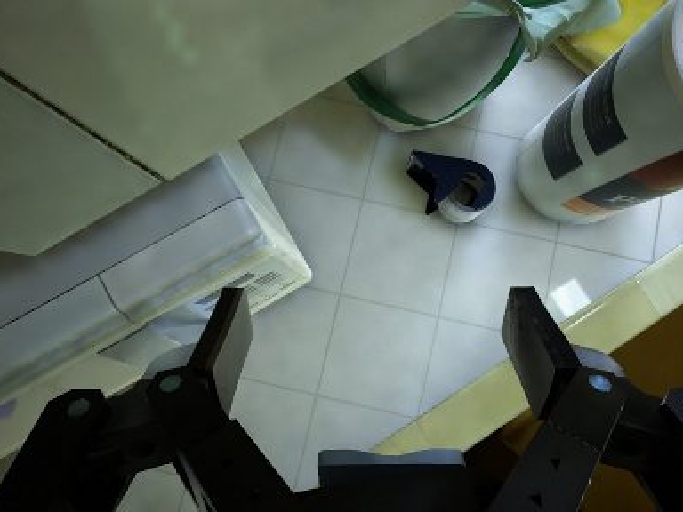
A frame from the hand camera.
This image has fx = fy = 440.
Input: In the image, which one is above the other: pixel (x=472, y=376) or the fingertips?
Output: The fingertips.
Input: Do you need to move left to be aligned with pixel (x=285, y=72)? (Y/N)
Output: Y.
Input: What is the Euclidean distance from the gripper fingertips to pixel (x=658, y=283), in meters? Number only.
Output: 0.449
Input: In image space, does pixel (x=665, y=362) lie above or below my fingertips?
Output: Below.
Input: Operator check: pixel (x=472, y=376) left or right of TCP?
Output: right
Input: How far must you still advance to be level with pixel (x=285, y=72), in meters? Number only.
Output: 0.006
